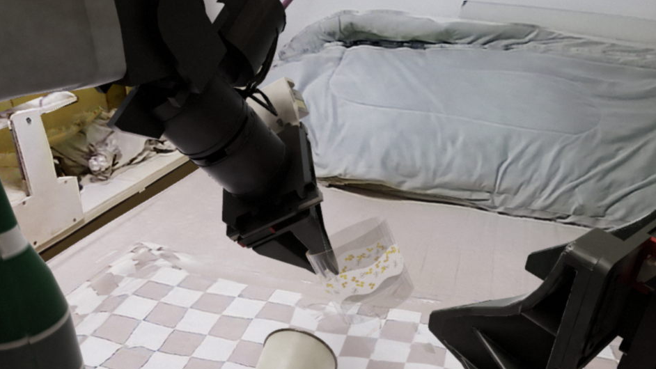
Tell me if the clear ribbed cup at [375, 273] would slide into a 0.03 m opening without touching the sides. Return JSON. -> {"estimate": false}
Can you see whether the green bottle or the whitish panel is farther from the camera? Return JSON. -> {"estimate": "whitish panel"}
So how far away from us is the clear ribbed cup at [375, 273] in this picture? Use meters. Return JSON. -> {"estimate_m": 0.399}
